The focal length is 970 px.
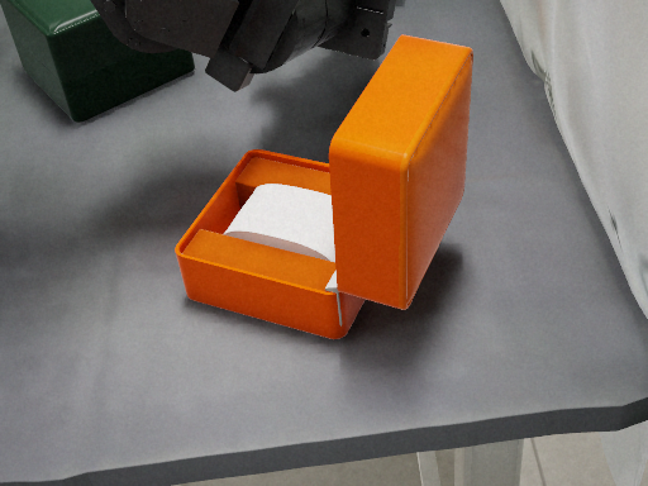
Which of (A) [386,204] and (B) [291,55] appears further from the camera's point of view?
(B) [291,55]

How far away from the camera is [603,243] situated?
22.24 inches

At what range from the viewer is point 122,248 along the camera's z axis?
1.959ft

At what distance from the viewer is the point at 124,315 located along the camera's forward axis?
556 millimetres

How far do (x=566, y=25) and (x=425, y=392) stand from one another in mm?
216

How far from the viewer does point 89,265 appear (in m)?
0.589

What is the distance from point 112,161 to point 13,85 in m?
0.138

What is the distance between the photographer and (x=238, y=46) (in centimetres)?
54.0

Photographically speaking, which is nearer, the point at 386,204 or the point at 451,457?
the point at 386,204

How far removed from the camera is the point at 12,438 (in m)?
0.500

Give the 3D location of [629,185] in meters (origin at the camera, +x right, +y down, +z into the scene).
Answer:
(0.153, -0.029, 0.484)

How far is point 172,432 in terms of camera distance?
49.4 cm

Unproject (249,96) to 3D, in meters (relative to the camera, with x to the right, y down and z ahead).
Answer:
(-0.054, -0.106, 0.702)

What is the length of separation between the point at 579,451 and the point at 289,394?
3.000 ft

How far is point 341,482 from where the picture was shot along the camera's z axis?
1.314 meters

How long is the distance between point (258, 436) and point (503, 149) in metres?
0.263

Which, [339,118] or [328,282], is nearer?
[328,282]
